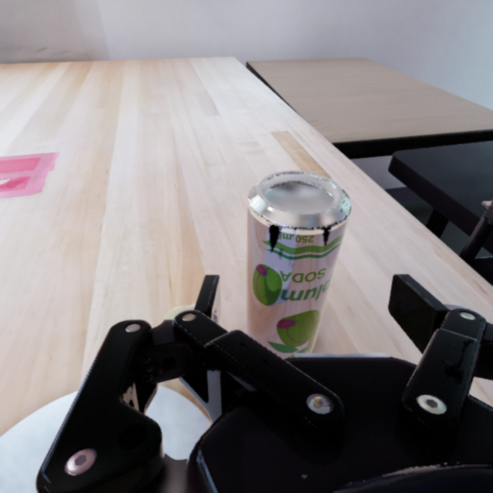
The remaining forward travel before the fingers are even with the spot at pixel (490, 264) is 6 inches.
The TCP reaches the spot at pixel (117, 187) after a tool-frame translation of 8 inches left, 0 inches up and 11 inches forward.
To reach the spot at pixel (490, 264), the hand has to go right.
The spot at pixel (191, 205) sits 10 inches from the gripper's fingertips.
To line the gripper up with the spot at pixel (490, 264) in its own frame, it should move 9 inches right and 2 inches down.
